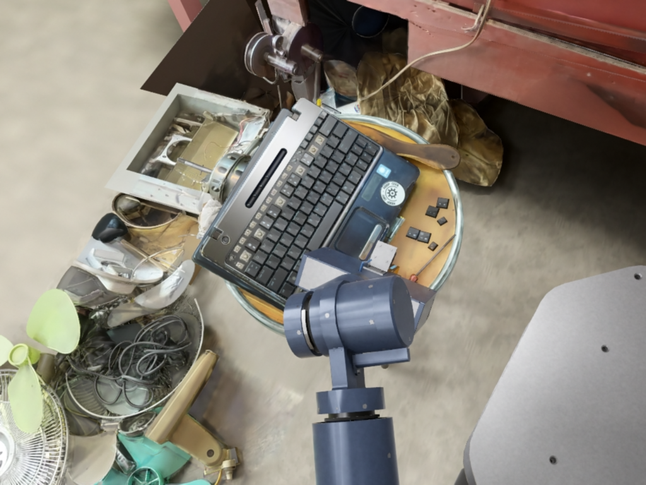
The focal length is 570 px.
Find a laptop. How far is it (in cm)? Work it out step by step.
Pixel: (375, 184)
Edge pixels: (261, 292), (361, 132)
Span in pixels = √((361 - 261)² + (292 - 132)²) = 189 px
Real span ≈ 28.8 cm
Depth = focal length · real span / span in pixels = 570 · 28.8 / 189 = 86.9 cm
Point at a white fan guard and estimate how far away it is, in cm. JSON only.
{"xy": [28, 458], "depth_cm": 137.1}
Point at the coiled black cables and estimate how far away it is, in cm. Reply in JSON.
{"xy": [144, 353], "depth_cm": 136.5}
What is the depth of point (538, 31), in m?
0.95
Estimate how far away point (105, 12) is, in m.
2.03
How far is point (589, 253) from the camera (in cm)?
139.3
